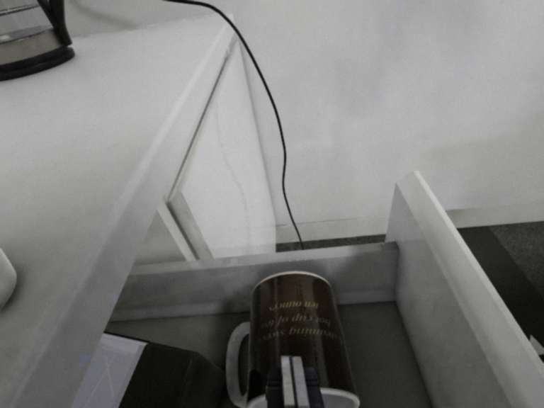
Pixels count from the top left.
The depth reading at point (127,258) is 0.185 meters.
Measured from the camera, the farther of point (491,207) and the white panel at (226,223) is point (491,207).
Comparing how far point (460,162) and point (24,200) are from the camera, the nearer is point (24,200).
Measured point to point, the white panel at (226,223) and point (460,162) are 0.929 meters apart.
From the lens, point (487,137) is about 0.915 meters away.
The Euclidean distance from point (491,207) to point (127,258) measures 1.358 meters.
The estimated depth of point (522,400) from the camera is 0.139 meters.
